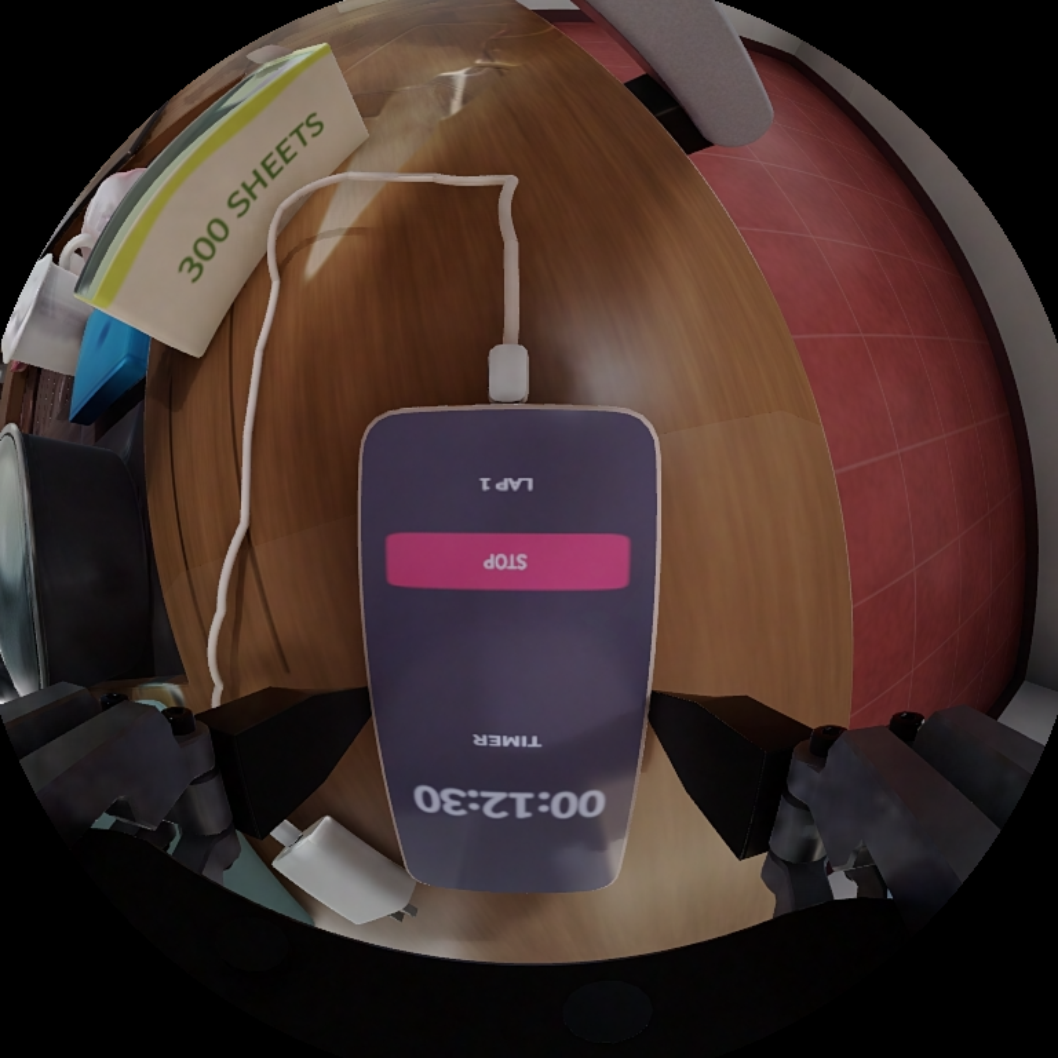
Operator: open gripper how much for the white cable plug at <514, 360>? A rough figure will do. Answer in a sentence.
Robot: I'd estimate 1 cm.
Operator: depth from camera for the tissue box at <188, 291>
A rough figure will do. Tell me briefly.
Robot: 9 cm from the camera.
